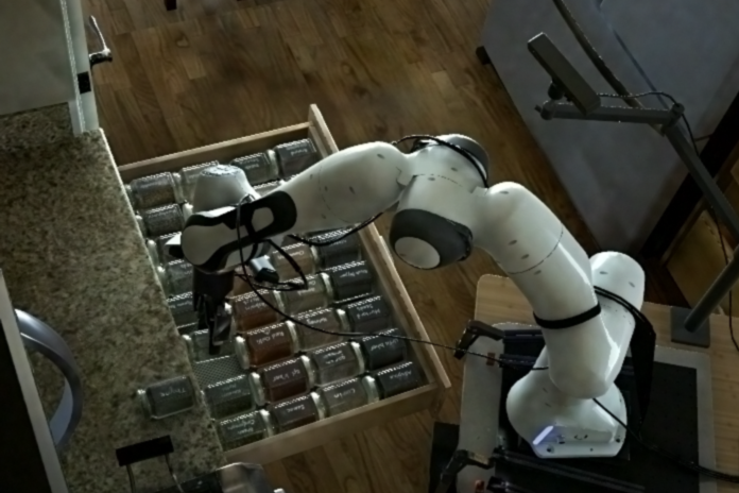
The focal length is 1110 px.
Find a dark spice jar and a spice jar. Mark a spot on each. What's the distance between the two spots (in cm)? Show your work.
Dark spice jar: pixel (368, 313), depth ≈ 215.0 cm
Spice jar: pixel (200, 357), depth ≈ 199.9 cm
Offset across the image ≈ 30.9 cm
Depth offset = 215.0 - 199.9 = 15.1 cm
Straight-line distance = √(offset across the image² + depth offset²) = √(30.9² + 15.1²) = 34.4 cm
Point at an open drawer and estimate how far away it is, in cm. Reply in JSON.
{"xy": [356, 419], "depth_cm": 204.3}
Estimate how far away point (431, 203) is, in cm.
155.1
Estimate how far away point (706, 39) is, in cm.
253.1
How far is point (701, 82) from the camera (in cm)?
259.7
